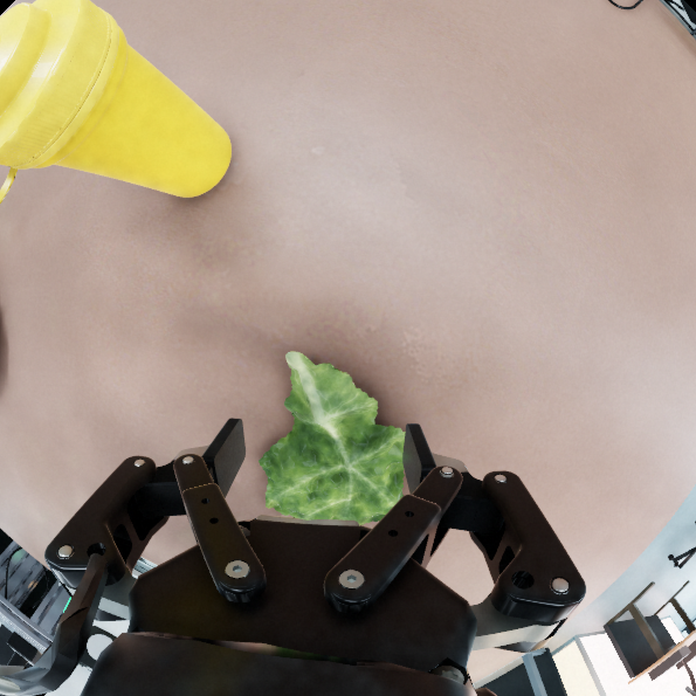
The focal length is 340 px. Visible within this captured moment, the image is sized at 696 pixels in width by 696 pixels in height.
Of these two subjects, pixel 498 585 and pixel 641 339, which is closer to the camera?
pixel 498 585

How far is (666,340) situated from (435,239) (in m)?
0.27

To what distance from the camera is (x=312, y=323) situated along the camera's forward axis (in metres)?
0.23

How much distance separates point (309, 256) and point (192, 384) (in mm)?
131

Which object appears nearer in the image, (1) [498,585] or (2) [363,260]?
(1) [498,585]

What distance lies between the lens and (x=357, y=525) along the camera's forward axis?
0.09 m

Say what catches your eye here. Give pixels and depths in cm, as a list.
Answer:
- yellow sauce bottle [140,136]: 10.2 cm

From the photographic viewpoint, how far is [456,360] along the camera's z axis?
233mm

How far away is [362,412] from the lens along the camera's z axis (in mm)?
231

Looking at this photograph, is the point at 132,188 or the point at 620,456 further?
the point at 620,456

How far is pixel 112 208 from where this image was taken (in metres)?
0.20

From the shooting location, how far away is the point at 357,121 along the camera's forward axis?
0.19 m

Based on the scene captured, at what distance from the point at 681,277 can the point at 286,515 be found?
44.3 cm

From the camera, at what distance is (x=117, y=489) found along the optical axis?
0.08m

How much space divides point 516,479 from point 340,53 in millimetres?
271

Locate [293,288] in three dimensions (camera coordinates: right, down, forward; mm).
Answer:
(-37, -40, 220)

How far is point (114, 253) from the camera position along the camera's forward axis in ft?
0.69

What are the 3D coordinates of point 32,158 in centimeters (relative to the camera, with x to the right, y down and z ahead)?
(-10.4, -6.4, 6.3)
